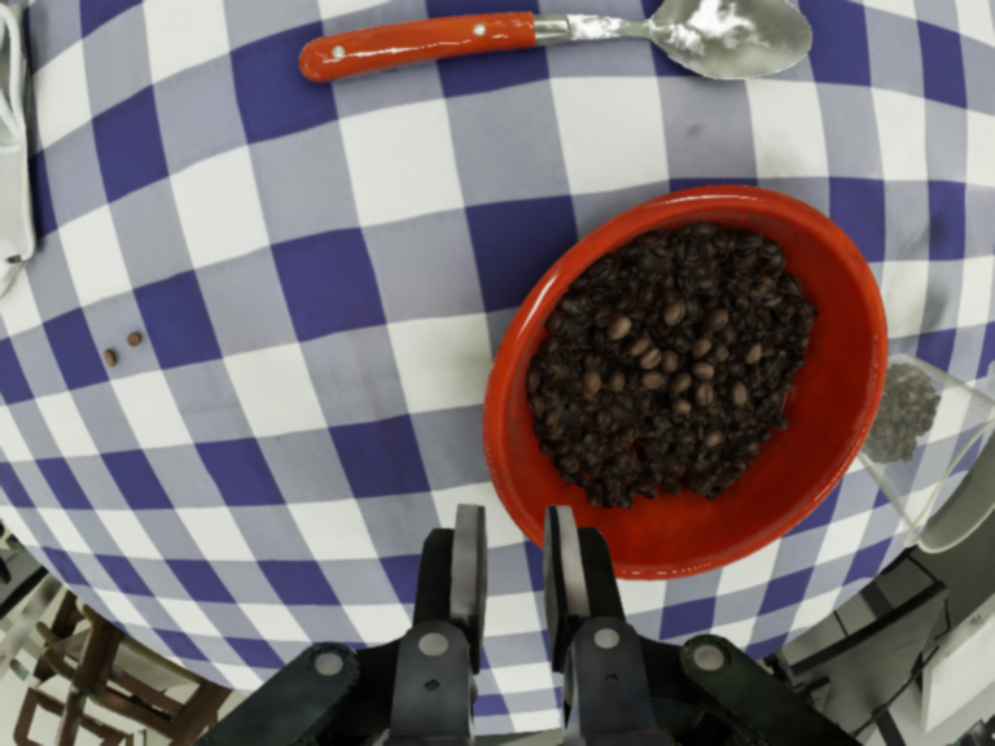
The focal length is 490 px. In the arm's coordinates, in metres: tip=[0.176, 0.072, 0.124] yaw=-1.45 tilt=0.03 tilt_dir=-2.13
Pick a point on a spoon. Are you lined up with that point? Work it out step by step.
Spoon: at (679, 35)
Where the gripper would land: (506, 436)
Error right in the image ≈ 0.069 m
Error up in the image ≈ 0.143 m
Image right, in the arm's axes = (cos(yaw), sin(yaw)) = (cos(-1.45), sin(-1.45)) = (0.121, -0.993)
Image up, in the arm's axes = (-sin(yaw), cos(yaw)) = (0.993, 0.121)
Move = error right × image right + error up × image up = 0.069 × (0.121, -0.993) + 0.143 × (0.993, 0.121) = (0.150, -0.051) m
Target = tip + move = (0.176, 0.072) + (0.150, -0.051) = (0.326, 0.021) m
Distance to move = √(0.150² + (-0.051)²) = 0.158 m
Lined up (within 0.02 m)? 0.158 ≥ 0.02, so no
